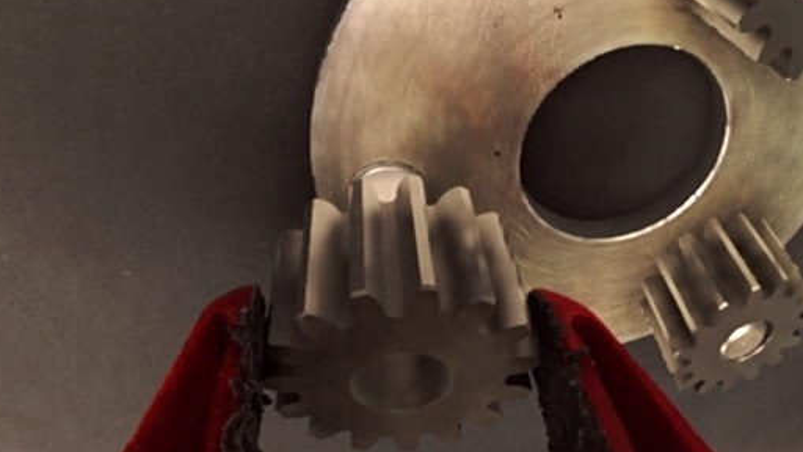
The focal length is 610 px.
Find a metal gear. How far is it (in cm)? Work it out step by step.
Pixel: (417, 346)
Edges: (263, 350), (520, 278)
Span in pixels = sqrt((520 - 263)^2 + (350 - 278)^2) = 267 px
True span ≈ 3.8 cm
Depth = focal length * true span / span in pixels = 610 * 3.8 / 267 = 8.7 cm
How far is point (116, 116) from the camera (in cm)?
12.8
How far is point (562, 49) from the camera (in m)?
0.112
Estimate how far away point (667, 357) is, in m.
0.133
